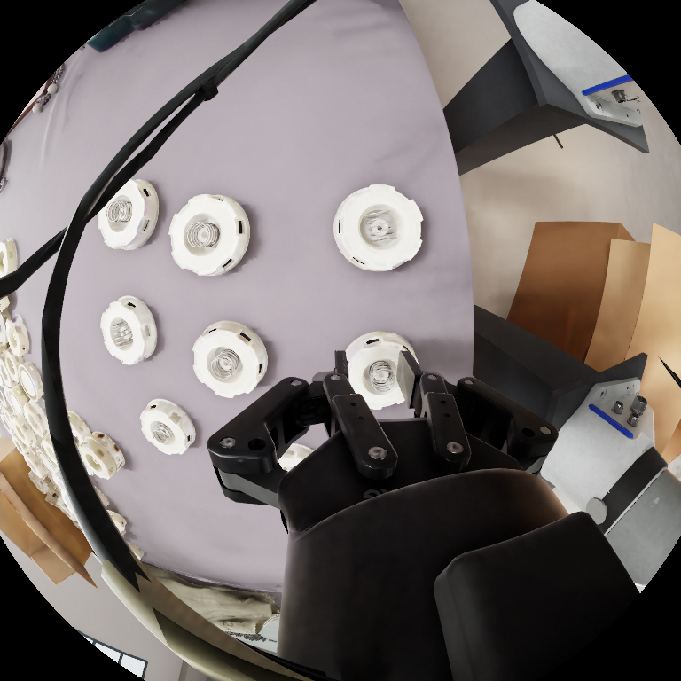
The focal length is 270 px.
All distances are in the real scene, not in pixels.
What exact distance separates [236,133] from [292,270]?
126 millimetres

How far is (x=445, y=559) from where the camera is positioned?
27 mm

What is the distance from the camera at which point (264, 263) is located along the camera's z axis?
0.20m

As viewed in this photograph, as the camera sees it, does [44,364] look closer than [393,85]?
Yes

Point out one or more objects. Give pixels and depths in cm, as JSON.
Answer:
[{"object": "cream round cap", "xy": [105, 460], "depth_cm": 23.3}, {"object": "grey spring", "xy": [191, 226], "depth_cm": 16.0}, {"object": "white cap", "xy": [238, 243], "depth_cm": 17.4}]

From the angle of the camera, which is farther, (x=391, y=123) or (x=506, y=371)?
(x=506, y=371)

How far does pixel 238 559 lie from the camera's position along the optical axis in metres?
0.36

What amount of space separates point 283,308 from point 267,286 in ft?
0.07

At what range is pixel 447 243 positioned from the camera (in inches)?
7.62

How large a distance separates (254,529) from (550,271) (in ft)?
3.60

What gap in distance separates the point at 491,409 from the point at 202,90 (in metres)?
0.18

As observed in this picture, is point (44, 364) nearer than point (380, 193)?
Yes

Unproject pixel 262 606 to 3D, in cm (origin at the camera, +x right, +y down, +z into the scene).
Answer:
(-17.3, 59.5, 37.5)

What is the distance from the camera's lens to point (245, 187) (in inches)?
6.90

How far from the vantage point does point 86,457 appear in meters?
0.23

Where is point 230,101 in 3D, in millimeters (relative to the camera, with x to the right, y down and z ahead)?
(-91, -196, 147)

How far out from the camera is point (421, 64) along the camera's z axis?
0.448ft

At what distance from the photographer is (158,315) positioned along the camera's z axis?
206 millimetres
